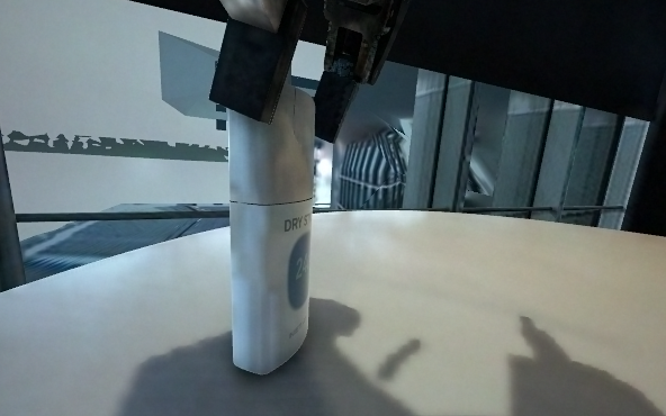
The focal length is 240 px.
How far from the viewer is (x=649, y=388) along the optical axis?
0.105 m

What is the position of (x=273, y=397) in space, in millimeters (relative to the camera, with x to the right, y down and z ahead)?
(-23, 73, 93)

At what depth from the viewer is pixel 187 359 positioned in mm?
109

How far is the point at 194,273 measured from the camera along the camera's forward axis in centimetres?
18.9

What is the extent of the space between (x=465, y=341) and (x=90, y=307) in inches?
8.41

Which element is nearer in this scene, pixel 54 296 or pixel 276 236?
pixel 276 236

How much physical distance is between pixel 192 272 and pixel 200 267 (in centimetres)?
1.1

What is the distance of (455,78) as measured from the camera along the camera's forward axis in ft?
4.369

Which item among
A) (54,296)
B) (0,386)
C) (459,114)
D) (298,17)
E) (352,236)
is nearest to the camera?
(298,17)

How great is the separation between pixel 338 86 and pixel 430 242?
0.238 meters

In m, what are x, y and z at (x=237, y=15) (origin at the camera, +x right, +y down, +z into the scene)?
(-0.027, -0.056, 0.067)

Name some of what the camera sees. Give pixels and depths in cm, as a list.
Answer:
- white container (264,245): 9.1 cm

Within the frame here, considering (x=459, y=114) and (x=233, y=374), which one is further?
(x=459, y=114)

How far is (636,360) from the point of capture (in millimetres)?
121

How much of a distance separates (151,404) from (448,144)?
1562mm

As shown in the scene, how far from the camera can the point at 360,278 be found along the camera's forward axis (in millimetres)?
196

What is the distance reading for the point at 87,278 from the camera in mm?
174

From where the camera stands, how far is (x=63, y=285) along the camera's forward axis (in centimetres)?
16.4
